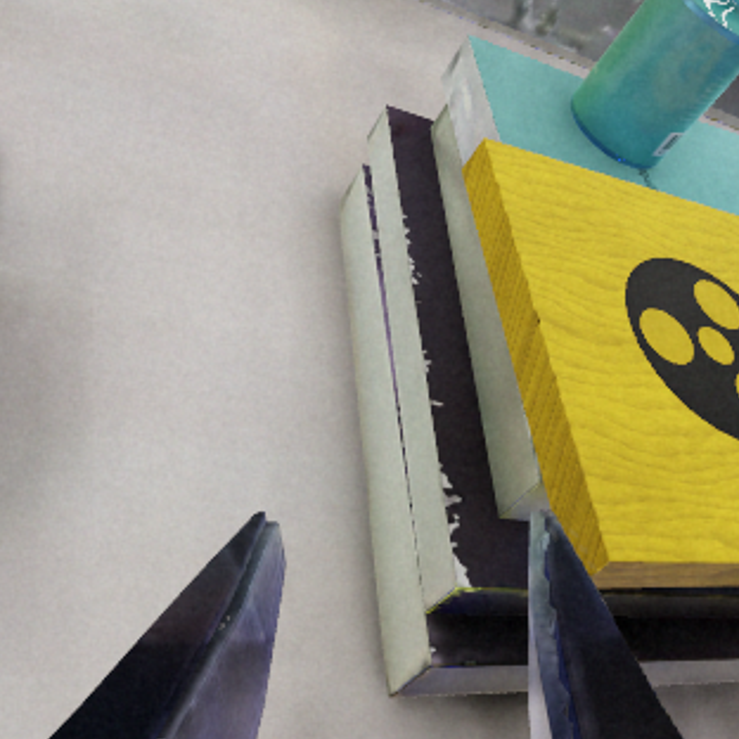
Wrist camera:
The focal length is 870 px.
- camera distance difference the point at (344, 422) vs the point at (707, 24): 5 cm.
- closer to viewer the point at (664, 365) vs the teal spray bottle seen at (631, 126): The point at (664, 365).
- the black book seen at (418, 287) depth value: 31 cm.
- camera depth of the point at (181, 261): 34 cm.
